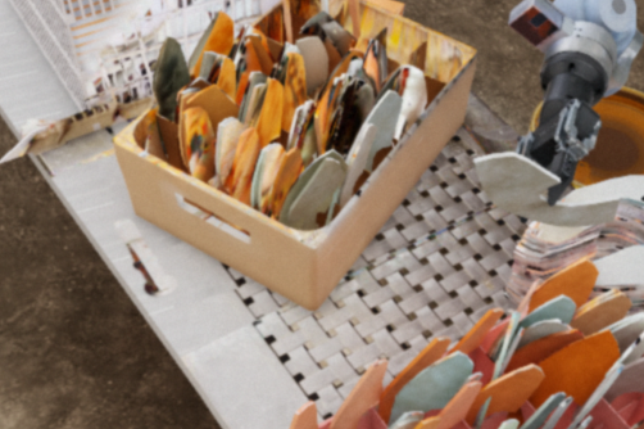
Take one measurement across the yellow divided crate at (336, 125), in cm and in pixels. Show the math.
True span ≈ 36.5 cm
Edge pixels: (160, 51), (410, 189)
Span in pixels = √((410 − 160)² + (189 − 51)²) = 286 px
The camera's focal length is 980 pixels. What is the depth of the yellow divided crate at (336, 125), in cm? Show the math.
Depth = focal length × true span / span in pixels = 980 × 36.5 / 286 = 125.1 cm
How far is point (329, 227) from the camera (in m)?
1.155
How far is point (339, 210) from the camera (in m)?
1.195
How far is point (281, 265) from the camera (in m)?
1.198
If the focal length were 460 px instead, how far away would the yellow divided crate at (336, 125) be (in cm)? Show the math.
Depth = focal length × true span / span in pixels = 460 × 36.5 / 286 = 58.7 cm
